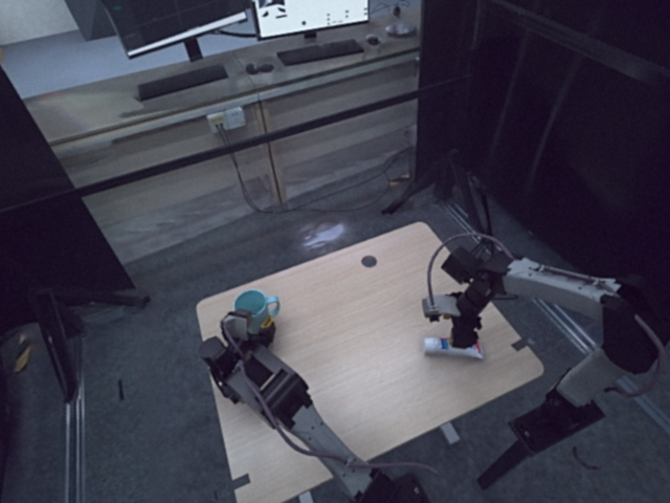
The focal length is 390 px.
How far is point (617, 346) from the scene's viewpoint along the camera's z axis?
602 mm

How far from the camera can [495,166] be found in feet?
7.11

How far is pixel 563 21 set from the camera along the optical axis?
1508 millimetres

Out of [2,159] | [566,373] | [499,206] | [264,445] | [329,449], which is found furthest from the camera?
[499,206]

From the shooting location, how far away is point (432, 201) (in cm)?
247.7

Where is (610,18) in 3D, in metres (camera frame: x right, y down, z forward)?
(0.945, -0.798, 1.324)

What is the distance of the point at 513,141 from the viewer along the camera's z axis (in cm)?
194.5

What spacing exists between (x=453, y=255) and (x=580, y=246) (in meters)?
1.38

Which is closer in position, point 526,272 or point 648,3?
point 526,272

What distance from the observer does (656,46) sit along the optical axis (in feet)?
4.18

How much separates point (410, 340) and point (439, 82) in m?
1.35

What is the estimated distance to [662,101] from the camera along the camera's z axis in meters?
1.33

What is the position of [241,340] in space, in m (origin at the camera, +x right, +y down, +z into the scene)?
(-0.240, 0.226, 0.988)

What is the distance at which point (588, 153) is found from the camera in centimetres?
166.0

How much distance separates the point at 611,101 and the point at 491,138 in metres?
0.76

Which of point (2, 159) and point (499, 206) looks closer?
point (2, 159)

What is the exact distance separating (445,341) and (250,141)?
109.6 cm

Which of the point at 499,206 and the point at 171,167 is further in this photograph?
the point at 499,206

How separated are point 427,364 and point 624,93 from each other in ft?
4.19

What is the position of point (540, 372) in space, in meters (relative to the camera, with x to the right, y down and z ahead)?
(0.521, 0.306, 0.978)

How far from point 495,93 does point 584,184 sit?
2.189 feet

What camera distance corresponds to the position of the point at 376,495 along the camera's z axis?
27.60 inches

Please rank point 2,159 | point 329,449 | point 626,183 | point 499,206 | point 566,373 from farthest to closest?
point 499,206
point 626,183
point 2,159
point 566,373
point 329,449
